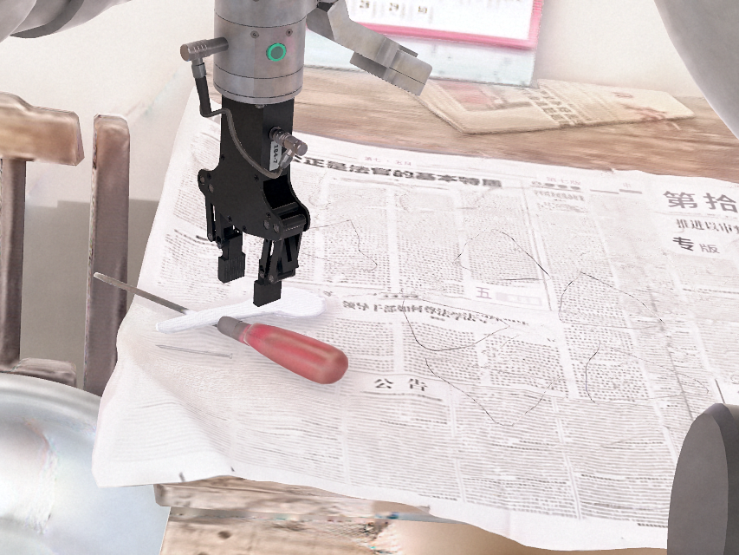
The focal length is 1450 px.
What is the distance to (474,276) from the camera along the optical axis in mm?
1117

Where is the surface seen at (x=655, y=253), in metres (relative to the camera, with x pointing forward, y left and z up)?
(1.192, -0.235, 0.020)

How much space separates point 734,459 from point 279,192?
43.5 cm

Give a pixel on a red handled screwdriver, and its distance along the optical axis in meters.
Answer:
(296, 351), 0.945 meters

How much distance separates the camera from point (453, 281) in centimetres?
110.3

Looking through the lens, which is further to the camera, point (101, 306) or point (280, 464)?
point (101, 306)

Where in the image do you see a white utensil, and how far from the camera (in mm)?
[302,301], 1033 mm

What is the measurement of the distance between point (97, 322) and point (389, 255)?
0.292 metres

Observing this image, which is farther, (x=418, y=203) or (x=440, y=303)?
(x=418, y=203)

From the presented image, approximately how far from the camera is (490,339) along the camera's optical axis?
3.390 ft

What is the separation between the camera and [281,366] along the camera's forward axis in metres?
0.959

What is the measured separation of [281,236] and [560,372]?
8.93 inches

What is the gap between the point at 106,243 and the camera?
1231mm

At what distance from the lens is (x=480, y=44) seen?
148.5cm

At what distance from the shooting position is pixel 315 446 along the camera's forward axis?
885 millimetres

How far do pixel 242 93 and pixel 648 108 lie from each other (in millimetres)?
697

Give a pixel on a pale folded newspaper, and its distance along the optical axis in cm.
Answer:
(495, 114), 141.2 cm

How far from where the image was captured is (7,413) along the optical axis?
1.236 metres

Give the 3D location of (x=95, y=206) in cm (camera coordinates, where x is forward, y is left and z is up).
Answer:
(121.6, 23.0, 5.9)

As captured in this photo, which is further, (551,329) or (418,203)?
(418,203)
